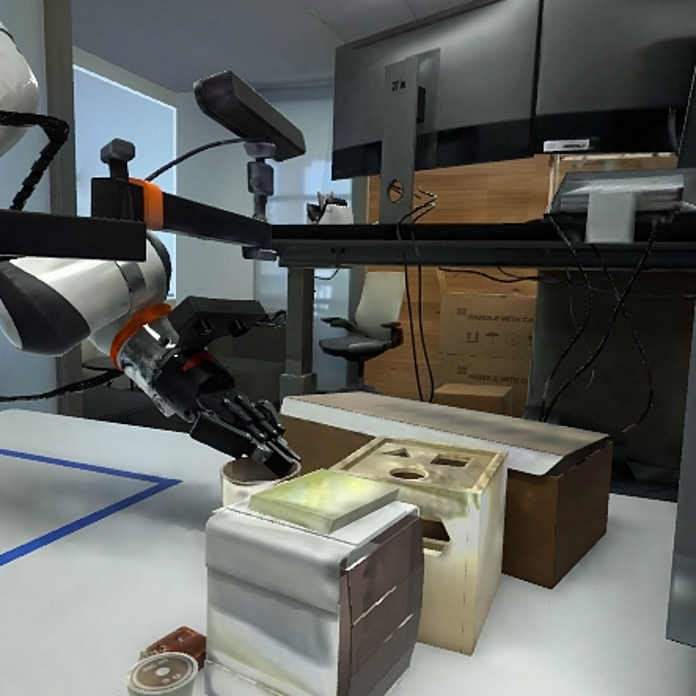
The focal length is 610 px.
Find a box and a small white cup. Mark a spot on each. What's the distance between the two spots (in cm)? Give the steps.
Box: pixel (318, 622), depth ~ 39.4 cm
Small white cup: pixel (146, 682), depth ~ 39.8 cm
Difference across the image ~ 11.9 cm
Depth difference = 39.8 - 39.4 = 0.4 cm
Straight-line distance = sqrt(difference across the image**2 + depth difference**2) = sqrt(11.9**2 + 0.4**2) = 11.9 cm
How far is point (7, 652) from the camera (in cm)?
50.1
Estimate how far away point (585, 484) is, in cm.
69.0
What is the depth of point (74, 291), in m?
0.601
